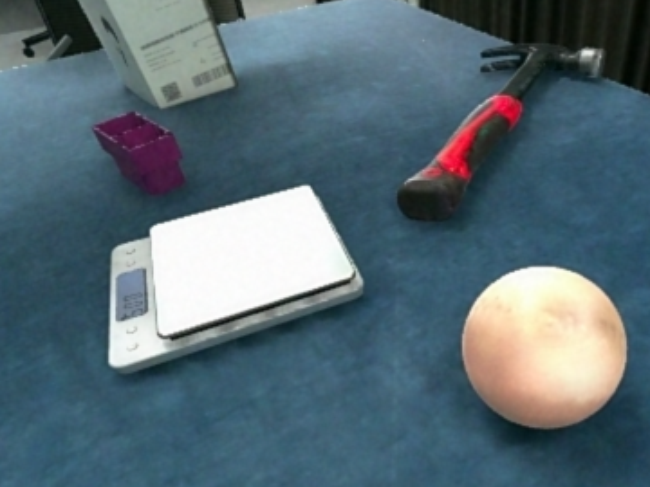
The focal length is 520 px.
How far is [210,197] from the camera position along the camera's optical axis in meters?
0.39

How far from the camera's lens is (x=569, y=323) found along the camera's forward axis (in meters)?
0.16

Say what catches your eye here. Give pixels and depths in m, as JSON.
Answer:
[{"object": "white cardboard box", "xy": [177, 44], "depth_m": 0.515}, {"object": "digital scale", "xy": [266, 271], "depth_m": 0.282}, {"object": "purple holder", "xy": [150, 170], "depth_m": 0.391}, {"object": "pale ball", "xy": [533, 321], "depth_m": 0.165}]

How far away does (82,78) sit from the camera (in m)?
0.64

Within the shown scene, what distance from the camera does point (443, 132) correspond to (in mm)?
413

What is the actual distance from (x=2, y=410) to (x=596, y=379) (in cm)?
25.7

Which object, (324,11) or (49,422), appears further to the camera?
(324,11)

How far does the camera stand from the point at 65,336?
297mm

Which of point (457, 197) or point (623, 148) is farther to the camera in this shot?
point (623, 148)

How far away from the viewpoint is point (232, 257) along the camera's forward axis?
0.977 feet

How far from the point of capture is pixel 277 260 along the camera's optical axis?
0.29 metres

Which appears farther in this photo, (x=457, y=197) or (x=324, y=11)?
(x=324, y=11)

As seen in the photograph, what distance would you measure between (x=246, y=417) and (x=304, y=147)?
0.25 m

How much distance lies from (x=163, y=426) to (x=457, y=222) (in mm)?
193

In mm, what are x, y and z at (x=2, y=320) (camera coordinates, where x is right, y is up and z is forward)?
(-165, -44, 318)

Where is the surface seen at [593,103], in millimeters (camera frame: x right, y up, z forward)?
(228, 117, 413)

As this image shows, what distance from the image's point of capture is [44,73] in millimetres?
671

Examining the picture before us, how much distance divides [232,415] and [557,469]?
138 millimetres
